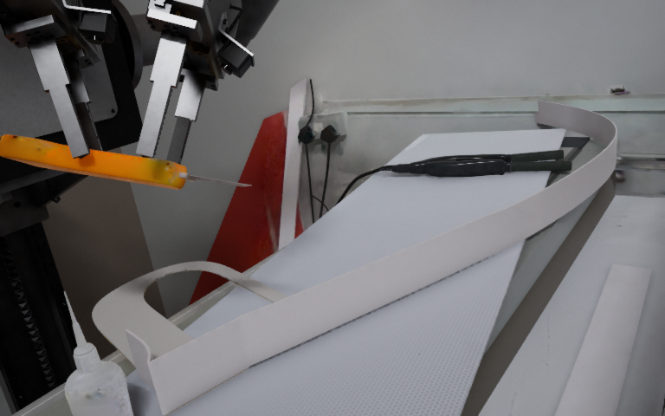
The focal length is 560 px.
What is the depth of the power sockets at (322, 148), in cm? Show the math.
Physical size ≈ 27.3 cm
Edge pixels: (322, 112), (322, 210)
Apparent size = 210 − 112 = 98 px
Depth = focal length × physical size / apparent size = 560 × 27.3 / 98 = 156.0 cm
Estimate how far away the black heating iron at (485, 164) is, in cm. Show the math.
Physical size ≈ 29.3 cm
Edge pixels: (379, 170), (557, 161)
Apparent size = √((557 − 379)² + (170 − 161)²) = 178 px
Depth = focal length × physical size / apparent size = 560 × 29.3 / 178 = 92.2 cm
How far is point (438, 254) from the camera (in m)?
0.600
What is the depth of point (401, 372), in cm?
47.1
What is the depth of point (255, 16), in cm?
88.1
